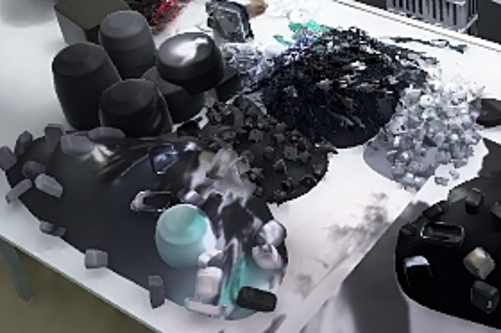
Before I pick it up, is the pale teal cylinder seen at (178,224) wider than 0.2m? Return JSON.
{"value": false}
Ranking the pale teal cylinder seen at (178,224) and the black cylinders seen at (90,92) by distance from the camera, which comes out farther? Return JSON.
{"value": "black cylinders"}
